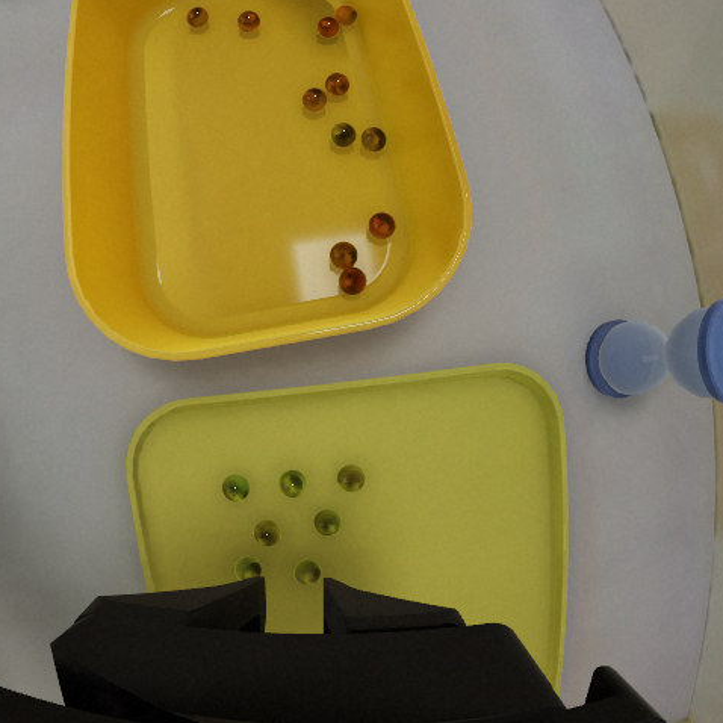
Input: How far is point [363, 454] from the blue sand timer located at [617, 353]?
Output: 5.2 inches
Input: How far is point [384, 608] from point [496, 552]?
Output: 7.0 inches
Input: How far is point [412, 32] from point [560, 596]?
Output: 11.1 inches
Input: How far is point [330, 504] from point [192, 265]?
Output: 5.2 inches
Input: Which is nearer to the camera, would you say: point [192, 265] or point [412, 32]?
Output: Point [412, 32]
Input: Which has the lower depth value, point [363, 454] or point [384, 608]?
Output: Point [384, 608]
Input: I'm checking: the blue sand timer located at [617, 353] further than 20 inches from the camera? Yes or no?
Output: No
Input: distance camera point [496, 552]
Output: 9.1 inches
